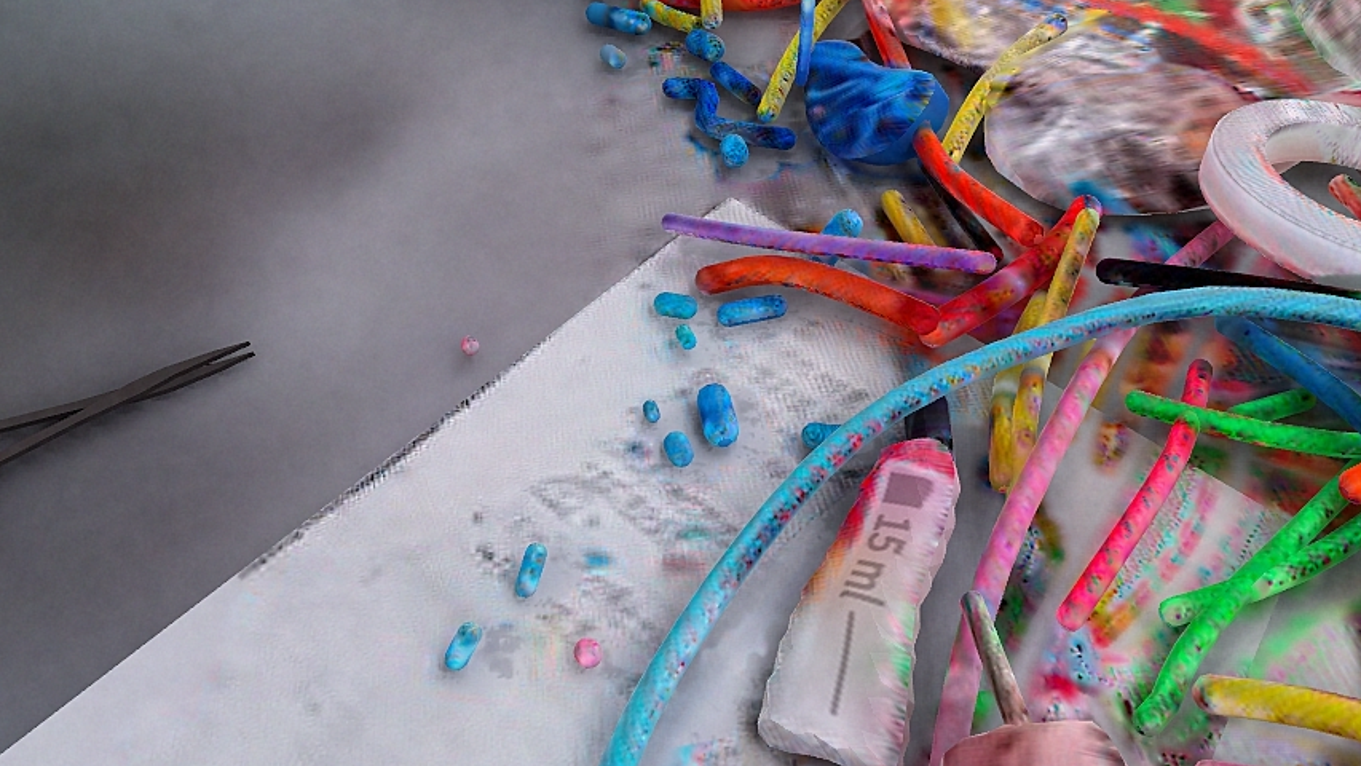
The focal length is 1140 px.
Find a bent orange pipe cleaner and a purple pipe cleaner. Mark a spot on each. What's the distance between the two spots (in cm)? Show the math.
Bent orange pipe cleaner: at (892, 310), depth ~ 26.4 cm
Purple pipe cleaner: at (674, 225), depth ~ 28.6 cm
Offset across the image ~ 5.7 cm
Depth offset = 28.6 - 26.4 = 2.2 cm
Straight-line distance = sqrt(offset across the image**2 + depth offset**2) = sqrt(5.7**2 + 2.2**2) = 6.1 cm
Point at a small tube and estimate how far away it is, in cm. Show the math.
Pixel: (824, 682)
Opposite edges: (828, 759), (892, 445)
Apparent size = sqrt((892 - 828)**2 + (759 - 445)**2) = 320 px
Actual size ~ 6.2 cm
Depth = focal length * actual size / apparent size = 1140 * 6.2 / 320 = 22.1 cm
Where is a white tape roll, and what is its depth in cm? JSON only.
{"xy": [1238, 187], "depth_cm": 26.5}
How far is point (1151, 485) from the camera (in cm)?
22.6
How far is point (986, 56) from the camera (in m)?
0.328
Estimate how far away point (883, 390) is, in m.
0.261
